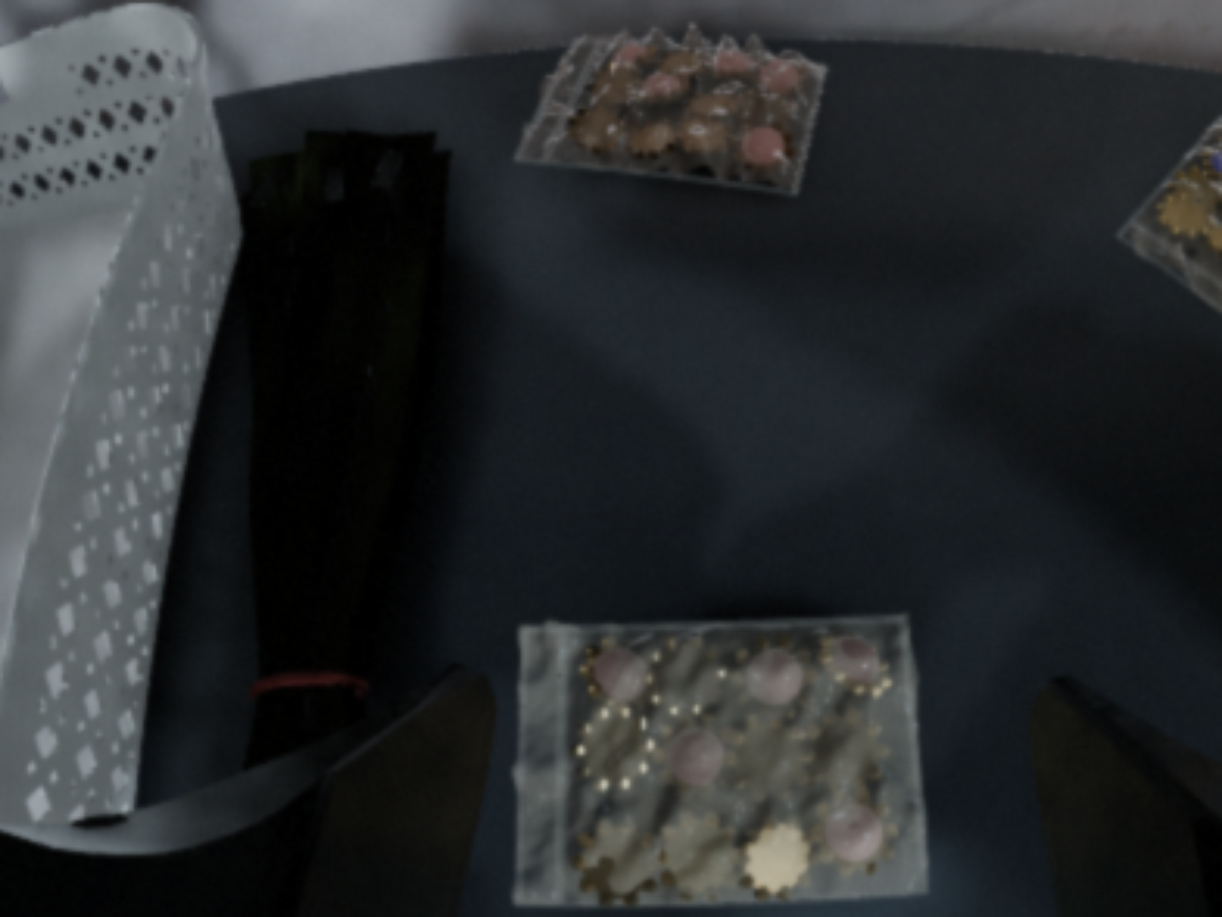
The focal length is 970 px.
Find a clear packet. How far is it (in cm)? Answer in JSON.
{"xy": [830, 781], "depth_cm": 17.9}
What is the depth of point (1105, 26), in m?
0.287
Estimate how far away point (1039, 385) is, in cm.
23.1
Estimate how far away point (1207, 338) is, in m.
0.238
